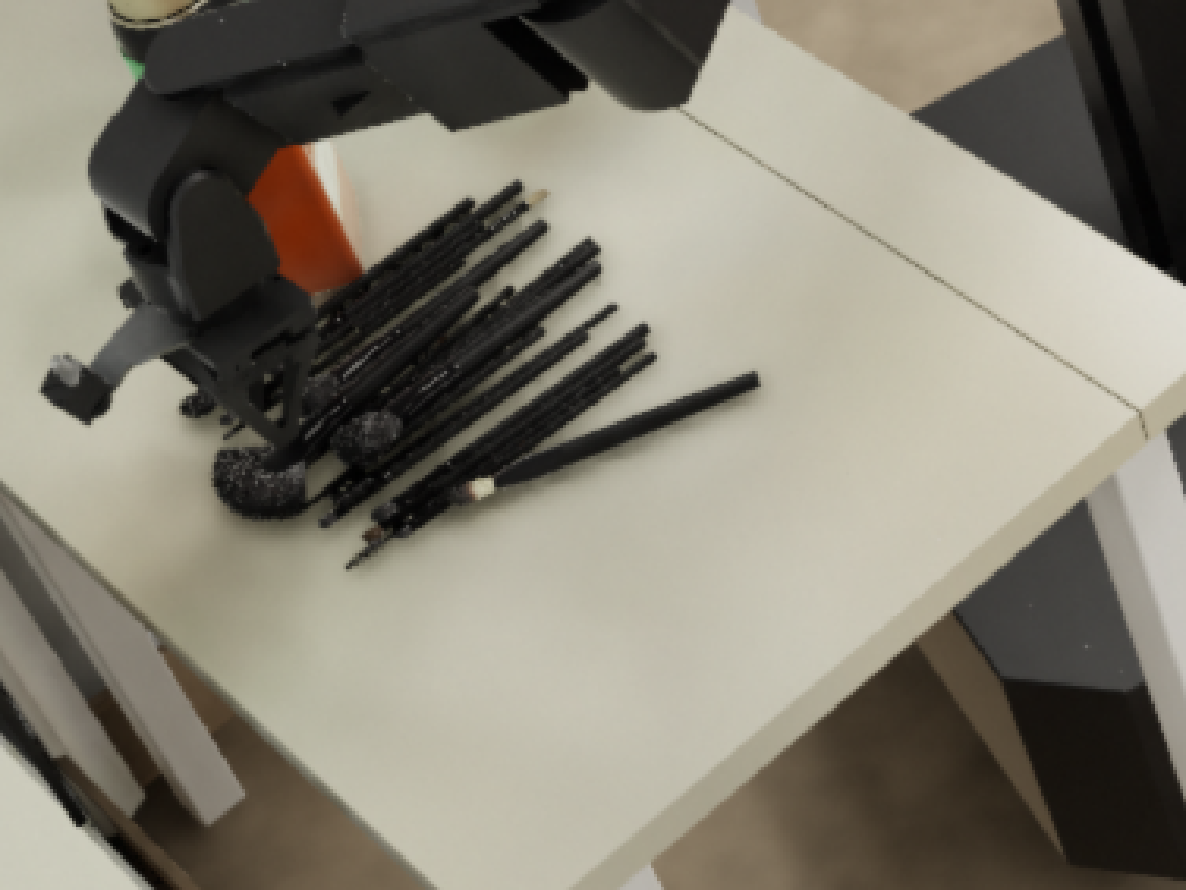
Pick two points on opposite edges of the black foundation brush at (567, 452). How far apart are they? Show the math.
True span ≈ 17.8 cm
Endpoints: (449, 500), (758, 377)
Span in pixels = √((758 − 449)² + (500 − 377)²) = 333 px
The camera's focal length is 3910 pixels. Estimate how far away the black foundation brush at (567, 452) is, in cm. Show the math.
Distance = focal length × true span ÷ span in pixels = 3910 × 17.8 ÷ 333 = 209.0 cm
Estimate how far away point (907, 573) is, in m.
1.996
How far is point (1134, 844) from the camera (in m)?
2.678
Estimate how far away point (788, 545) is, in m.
2.031
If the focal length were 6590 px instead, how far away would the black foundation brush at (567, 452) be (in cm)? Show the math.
Distance = focal length × true span ÷ span in pixels = 6590 × 17.8 ÷ 333 = 352.3 cm
